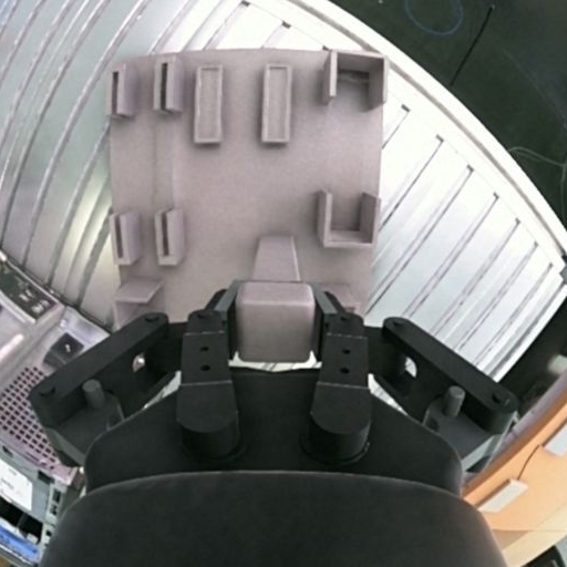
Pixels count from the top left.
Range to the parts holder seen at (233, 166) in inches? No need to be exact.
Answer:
9 in
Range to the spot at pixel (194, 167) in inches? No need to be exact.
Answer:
9 in
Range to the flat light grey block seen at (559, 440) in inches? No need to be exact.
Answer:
18 in
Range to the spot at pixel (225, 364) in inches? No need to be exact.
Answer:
3 in
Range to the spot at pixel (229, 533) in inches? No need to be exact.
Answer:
1 in
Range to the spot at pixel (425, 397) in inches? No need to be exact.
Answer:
4 in
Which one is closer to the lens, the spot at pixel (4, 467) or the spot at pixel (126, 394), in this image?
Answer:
the spot at pixel (126, 394)
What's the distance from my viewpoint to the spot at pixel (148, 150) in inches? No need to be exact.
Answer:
9 in
